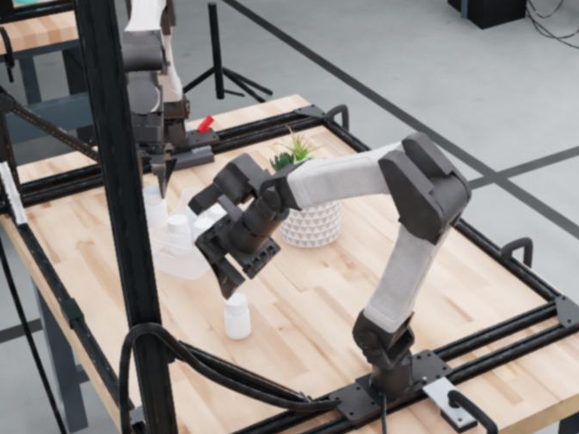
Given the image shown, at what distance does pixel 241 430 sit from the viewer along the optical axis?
4.813 feet

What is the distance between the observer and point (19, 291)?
3.111 m

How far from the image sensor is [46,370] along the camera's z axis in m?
2.783

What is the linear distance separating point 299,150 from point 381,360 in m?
0.571

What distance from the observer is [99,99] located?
1093mm

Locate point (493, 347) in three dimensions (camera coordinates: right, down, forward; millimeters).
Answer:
(345, 220, 1629)

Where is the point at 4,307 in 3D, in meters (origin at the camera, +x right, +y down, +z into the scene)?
(-0.872, 0.278, 3.045)

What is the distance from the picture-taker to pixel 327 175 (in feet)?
4.486

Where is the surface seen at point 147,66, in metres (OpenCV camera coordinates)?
(-0.246, -0.262, 1.710)

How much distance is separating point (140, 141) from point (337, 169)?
19.39 inches

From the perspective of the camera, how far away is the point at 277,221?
1485 mm

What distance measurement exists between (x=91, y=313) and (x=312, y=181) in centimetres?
58.4

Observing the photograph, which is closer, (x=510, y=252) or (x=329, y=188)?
(x=329, y=188)

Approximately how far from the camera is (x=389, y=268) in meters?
1.381

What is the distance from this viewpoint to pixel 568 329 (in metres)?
1.631

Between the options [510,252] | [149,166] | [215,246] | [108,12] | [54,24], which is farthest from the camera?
[54,24]

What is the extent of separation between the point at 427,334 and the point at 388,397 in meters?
0.203

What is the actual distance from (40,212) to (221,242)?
2.183 feet

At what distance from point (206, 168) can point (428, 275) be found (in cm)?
63.0

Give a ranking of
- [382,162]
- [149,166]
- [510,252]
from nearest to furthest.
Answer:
[382,162], [510,252], [149,166]

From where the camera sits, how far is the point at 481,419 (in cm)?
141.8

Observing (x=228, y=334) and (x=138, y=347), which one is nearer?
(x=138, y=347)

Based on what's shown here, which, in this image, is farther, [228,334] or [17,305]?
[17,305]
